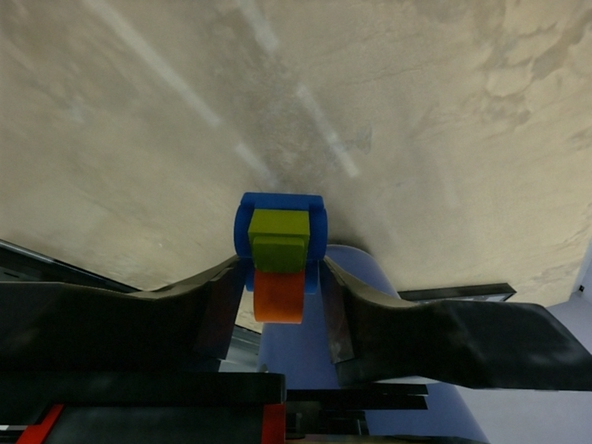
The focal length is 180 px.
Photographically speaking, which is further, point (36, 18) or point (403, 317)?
point (36, 18)

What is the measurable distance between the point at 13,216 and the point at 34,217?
0.024 metres

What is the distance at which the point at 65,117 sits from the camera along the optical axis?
168 millimetres

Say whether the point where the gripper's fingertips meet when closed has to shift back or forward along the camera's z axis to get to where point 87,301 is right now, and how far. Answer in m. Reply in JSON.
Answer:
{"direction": "back", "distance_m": 0.108}

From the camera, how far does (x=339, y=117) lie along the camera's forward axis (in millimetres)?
181

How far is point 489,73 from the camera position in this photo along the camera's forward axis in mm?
166

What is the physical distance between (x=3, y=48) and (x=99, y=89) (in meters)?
0.060

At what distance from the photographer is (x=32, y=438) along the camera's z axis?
0.81 inches

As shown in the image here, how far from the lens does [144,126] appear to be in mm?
177

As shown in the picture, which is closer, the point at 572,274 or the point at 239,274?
the point at 239,274

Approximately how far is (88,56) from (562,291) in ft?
3.072

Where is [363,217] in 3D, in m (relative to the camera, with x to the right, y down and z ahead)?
(0.100, -0.007, 0.264)

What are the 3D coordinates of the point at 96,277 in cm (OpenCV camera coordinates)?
(-34.2, 9.5, 30.8)

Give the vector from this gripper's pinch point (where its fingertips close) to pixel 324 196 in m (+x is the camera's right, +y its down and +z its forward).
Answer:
(0.048, -0.058, 0.096)

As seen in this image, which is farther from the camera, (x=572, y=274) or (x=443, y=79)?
(x=572, y=274)

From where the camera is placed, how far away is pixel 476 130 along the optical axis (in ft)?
0.646

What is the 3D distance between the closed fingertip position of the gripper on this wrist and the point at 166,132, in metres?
0.170

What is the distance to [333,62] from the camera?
0.508ft

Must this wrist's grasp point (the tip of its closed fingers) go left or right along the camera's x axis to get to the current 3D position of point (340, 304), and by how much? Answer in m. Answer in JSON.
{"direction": "right", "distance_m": 0.032}

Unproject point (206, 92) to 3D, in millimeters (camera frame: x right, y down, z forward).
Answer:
(-81, -117, 163)

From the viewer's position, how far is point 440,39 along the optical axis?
15.0cm

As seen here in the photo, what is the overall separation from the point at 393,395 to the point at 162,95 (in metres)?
0.253

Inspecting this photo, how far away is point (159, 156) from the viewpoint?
19.5cm

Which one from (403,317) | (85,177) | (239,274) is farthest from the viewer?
(85,177)

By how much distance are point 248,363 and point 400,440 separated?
79.6cm

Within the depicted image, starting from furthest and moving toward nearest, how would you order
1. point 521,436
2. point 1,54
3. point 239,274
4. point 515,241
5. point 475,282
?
point 521,436 > point 475,282 > point 515,241 > point 1,54 > point 239,274

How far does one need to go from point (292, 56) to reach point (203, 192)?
169 mm
